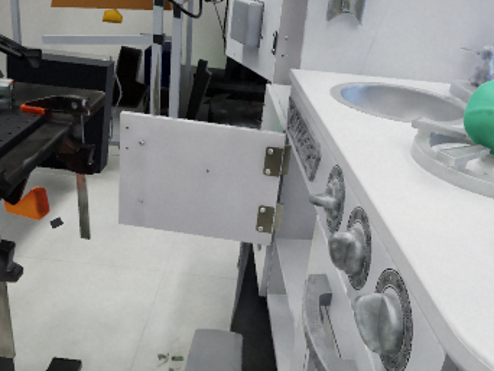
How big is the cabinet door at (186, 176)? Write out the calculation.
Real size ≈ 23.8 cm
Opposite edges: (119, 167), (278, 189)
Apparent size = √((278 - 119)² + (189 - 167)²) = 161 px
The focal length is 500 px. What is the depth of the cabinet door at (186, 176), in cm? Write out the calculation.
Distance = focal length · real size / apparent size = 500 · 23.8 / 161 = 73.9 cm
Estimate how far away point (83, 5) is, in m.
2.40
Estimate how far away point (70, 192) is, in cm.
207.8
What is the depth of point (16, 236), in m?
1.75
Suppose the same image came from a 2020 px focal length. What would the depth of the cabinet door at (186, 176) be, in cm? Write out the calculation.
Distance = focal length · real size / apparent size = 2020 · 23.8 / 161 = 298.6 cm
